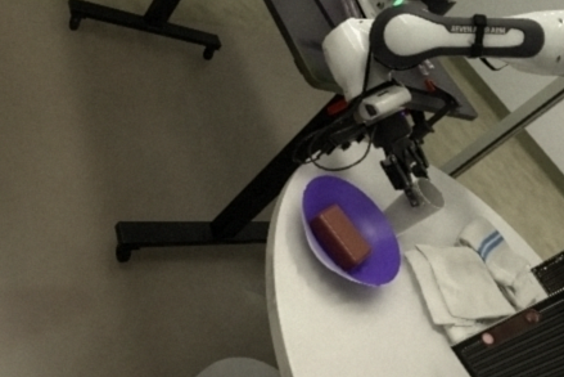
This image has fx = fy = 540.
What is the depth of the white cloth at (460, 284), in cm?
94.5
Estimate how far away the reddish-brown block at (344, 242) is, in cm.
82.7
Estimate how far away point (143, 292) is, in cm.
149.4
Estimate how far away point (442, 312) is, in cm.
90.1
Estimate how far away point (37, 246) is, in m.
1.413
